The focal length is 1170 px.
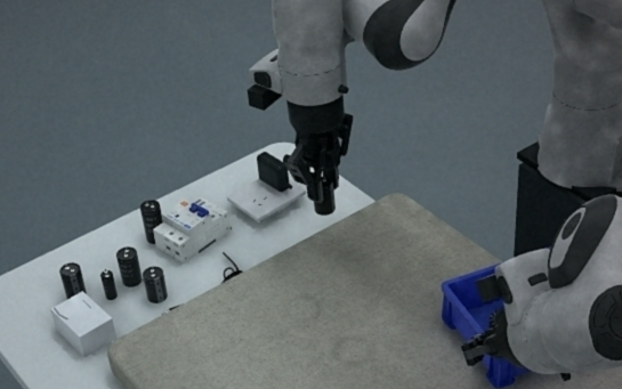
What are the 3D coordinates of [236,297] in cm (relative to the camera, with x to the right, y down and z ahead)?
(-10.2, 14.1, 159.4)

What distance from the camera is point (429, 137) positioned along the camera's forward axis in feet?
10.458

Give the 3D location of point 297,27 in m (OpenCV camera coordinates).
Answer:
(-0.017, -0.205, 1.440)

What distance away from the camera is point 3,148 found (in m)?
3.285

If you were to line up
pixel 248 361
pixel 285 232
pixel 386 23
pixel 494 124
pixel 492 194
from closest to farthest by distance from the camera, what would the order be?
pixel 386 23, pixel 248 361, pixel 285 232, pixel 492 194, pixel 494 124

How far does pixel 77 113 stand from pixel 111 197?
44.6cm

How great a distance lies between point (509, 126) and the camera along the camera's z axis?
320.5cm

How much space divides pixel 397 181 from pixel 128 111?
86.3cm

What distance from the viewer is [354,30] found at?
146.5cm

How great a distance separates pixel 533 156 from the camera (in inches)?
75.71

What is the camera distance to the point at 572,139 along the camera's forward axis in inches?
71.71

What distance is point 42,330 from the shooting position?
163.5 cm

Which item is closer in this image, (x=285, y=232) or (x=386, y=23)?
(x=386, y=23)

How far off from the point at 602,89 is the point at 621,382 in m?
0.511

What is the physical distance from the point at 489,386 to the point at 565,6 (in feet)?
1.974

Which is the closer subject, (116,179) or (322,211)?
(322,211)

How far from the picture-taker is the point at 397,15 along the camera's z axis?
4.600 ft
